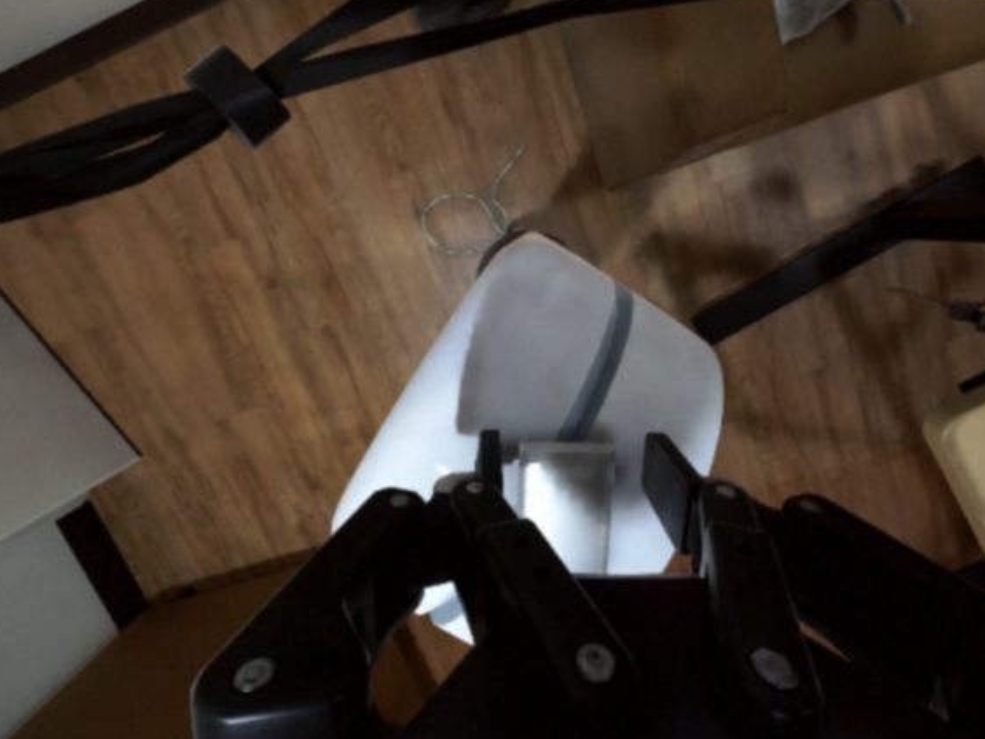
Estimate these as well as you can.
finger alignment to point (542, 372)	0.9 cm to the left and 2.5 cm up.
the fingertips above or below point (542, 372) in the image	Below.
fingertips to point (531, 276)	7.6 cm.
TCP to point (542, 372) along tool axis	1.8 cm.
